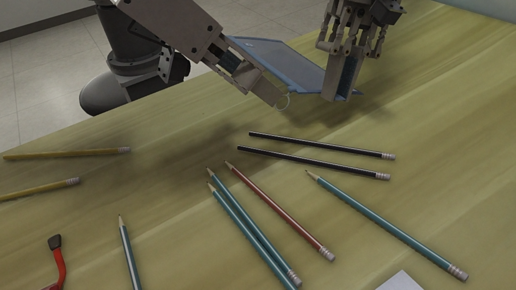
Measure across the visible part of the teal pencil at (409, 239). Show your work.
Real span ≈ 18.5 cm
Edges: (304, 170), (467, 278)
Span in pixels = √((467 - 304)² + (278 - 170)²) = 196 px
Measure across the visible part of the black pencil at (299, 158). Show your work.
Real span ≈ 18.7 cm
Edges: (237, 146), (390, 177)
Span in pixels = √((390 - 237)² + (177 - 146)²) = 156 px
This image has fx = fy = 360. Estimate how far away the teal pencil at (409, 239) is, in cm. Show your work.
Distance = focal length · real span / span in pixels = 360 · 18.5 / 196 = 34.0 cm
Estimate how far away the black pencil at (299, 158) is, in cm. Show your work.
Distance = focal length · real span / span in pixels = 360 · 18.7 / 156 = 43.2 cm
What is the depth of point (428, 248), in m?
0.319
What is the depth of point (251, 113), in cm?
52.3
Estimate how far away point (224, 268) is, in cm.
33.7
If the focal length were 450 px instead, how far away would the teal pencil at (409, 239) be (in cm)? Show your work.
Distance = focal length · real span / span in pixels = 450 · 18.5 / 196 = 42.5 cm
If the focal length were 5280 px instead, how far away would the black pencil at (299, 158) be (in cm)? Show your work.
Distance = focal length · real span / span in pixels = 5280 · 18.7 / 156 = 632.9 cm
